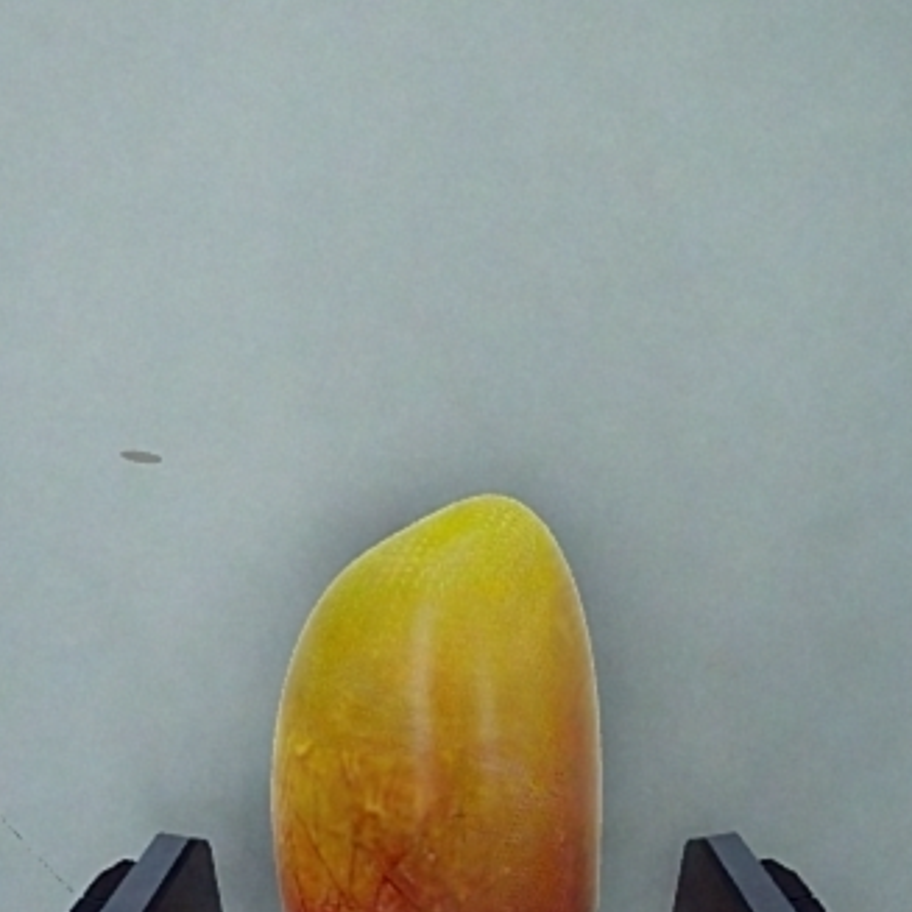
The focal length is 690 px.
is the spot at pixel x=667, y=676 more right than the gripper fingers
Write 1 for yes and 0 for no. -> 1
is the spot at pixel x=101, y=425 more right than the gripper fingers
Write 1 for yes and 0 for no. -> 0
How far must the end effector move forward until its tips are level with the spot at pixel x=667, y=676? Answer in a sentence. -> Along where the gripper points, the separation between its tips and the spot at pixel x=667, y=676 is 0.023 metres.
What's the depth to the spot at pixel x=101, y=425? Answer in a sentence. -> The distance from the camera to the spot at pixel x=101, y=425 is 0.107 metres.
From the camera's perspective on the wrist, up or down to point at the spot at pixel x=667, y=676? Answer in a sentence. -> In the wrist camera frame, the gripper points at the spot at pixel x=667, y=676 by going up.
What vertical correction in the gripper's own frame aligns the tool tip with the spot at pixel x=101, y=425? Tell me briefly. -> Move 0.069 metres up.
